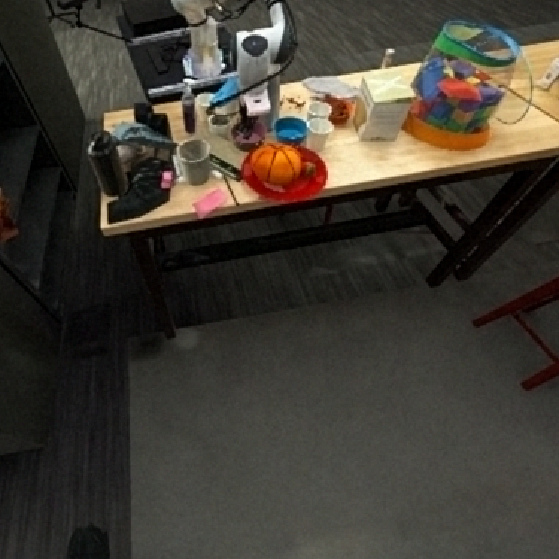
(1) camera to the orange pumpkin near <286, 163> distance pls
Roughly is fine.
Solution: 0.9 meters
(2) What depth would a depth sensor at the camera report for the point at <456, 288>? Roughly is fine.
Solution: 2.1 meters
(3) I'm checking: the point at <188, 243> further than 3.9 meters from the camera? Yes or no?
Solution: No
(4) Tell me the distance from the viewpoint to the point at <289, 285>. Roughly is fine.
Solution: 2.0 meters
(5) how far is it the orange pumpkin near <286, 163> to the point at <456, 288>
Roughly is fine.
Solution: 1.5 meters
